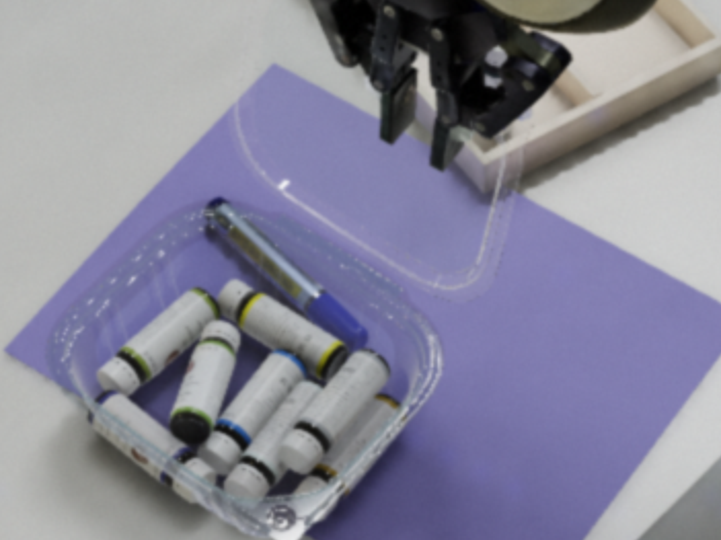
### What is the distance between the yellow banded bottle at (259, 319) and the clear plastic container at (206, 235), measured point to point (centimetres)? Roughly is fine. Don't use digits.
six centimetres

### Depth to the yellow banded bottle at (259, 319), please. Use centimetres. Roughly is fine. Don't use digits.
one hundred thirty-three centimetres

### Along the viewing direction, how far away is the spot at (621, 138) (centimetres)? Roughly is fine. Don't use digits.
one hundred forty-five centimetres

